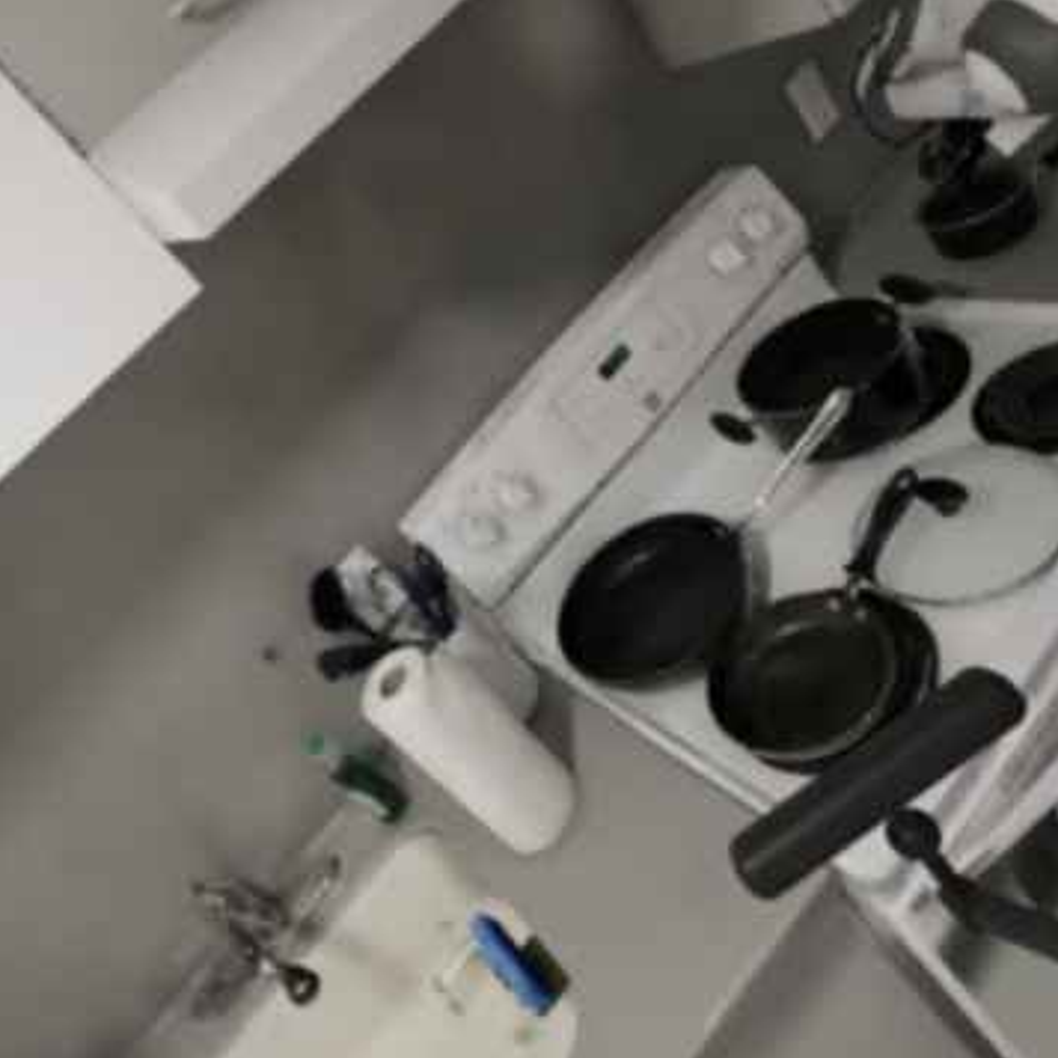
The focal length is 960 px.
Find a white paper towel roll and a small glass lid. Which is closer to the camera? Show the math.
White paper towel roll: pixel (530, 815), depth ≈ 108.5 cm
Small glass lid: pixel (979, 191), depth ≈ 133.9 cm
Comparison: 108.5 < 133.9
Answer: white paper towel roll
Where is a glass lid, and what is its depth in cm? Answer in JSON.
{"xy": [1011, 515], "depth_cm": 101.7}
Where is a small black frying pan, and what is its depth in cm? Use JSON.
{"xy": [794, 687], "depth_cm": 104.6}
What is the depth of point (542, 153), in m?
1.36
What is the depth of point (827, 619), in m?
1.07
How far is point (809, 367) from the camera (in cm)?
139.7
